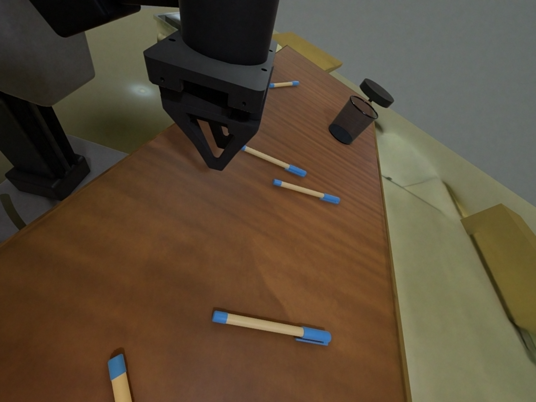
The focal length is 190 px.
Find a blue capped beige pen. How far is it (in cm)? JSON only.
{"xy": [118, 373], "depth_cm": 14.8}
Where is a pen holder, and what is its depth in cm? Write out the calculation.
Location: (345, 127)
Opposite edges: (333, 137), (368, 103)
Apparent span = √((368 - 333)² + (137 - 103)²) = 49 px
Real span ≈ 12.6 cm
Distance from the camera = focal length · real span / apparent span = 190 · 12.6 / 49 = 48.9 cm
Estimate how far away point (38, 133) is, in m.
0.509
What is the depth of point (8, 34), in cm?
29.5
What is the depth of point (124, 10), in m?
0.122
